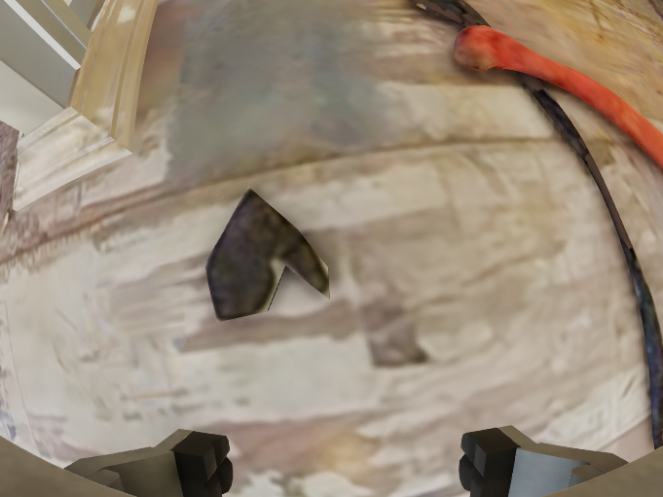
- How far ahead of the fingertips is the long dark curved strip at x=651, y=317, measured along the gripper's pointing direction?
- Close to 3.6cm.
- What's the planar correction from the current tool axis to the dark angular scrap?
- Approximately 3.4cm to the left and 5.4cm up.
- Fingertips to the surface at x=73, y=133: how far?
- Distance is 19.2cm.
- left or right to line up w/ the long dark curved strip at x=651, y=317?
- For the long dark curved strip at x=651, y=317, it's right.
- Is the dark angular scrap still farther away than 9cm along the line the tool tip is pointing?
- no
- State the distance between the gripper fingertips and the surface at x=498, y=63.
- Around 17.4cm, I'd say.
